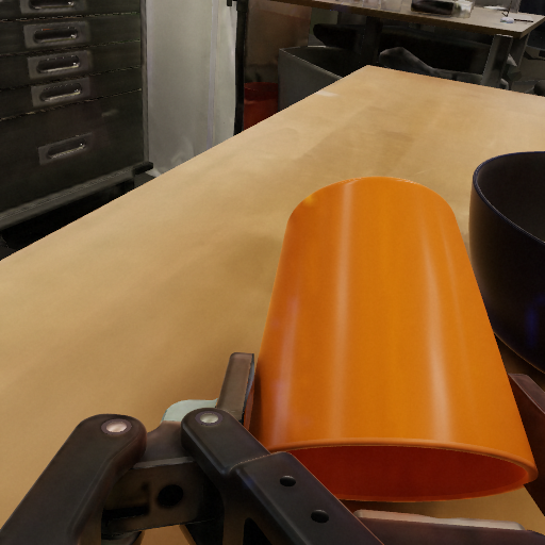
**Tell me whether the spot at (169, 345) is closer to the camera than the orange cup at (400, 309). Reply YES or NO.**
NO

**Say the depth of the spot at (129, 287). Say it as you would aloud.**
two hundred seventy millimetres

**How far from the camera would you say the spot at (78, 408) is? Say it as you would aloud.**
two hundred millimetres

**Quick sanity check: the spot at (52, 369) more than 130 millimetres out from the camera? Reply YES or NO.**
YES

**So how far away from us is the spot at (102, 361) in this picture? Say it as you would aloud.**
two hundred twenty-three millimetres

**what is distance of the spot at (502, 329) to the camera
Say it as you would aloud.**
two hundred forty-seven millimetres

